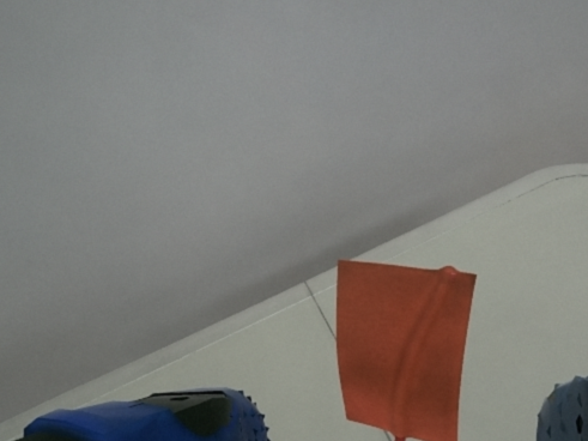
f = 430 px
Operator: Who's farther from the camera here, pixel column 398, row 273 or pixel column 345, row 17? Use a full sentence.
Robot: Comparing pixel column 398, row 273 with pixel column 345, row 17, the object at greater depth is pixel column 345, row 17.
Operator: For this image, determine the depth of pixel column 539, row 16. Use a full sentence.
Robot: The distance from the camera to pixel column 539, row 16 is 17.7 inches.
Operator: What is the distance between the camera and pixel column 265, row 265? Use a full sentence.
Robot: The estimated depth of pixel column 265, row 265 from the camera is 19.9 inches.
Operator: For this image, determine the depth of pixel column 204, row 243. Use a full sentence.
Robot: The camera is separated from pixel column 204, row 243 by 18.5 inches.
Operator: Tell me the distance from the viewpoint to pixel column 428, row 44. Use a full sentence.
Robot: The camera is separated from pixel column 428, row 44 by 16.9 inches.
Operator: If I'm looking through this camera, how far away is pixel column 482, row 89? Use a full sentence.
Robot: From the viewpoint of this photo, pixel column 482, row 89 is 18.7 inches away.
